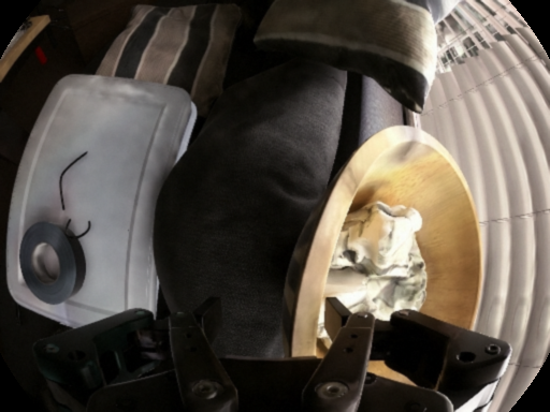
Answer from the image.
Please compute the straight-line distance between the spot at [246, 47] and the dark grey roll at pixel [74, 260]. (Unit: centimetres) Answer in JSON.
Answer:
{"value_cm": 88.0}
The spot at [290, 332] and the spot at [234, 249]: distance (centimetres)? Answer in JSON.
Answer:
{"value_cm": 16.1}
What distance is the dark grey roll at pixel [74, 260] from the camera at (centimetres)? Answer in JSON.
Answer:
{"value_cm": 25.0}
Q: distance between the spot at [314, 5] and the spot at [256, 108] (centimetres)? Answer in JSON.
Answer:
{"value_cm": 19.4}
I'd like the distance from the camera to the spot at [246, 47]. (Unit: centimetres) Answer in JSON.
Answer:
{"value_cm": 68.9}
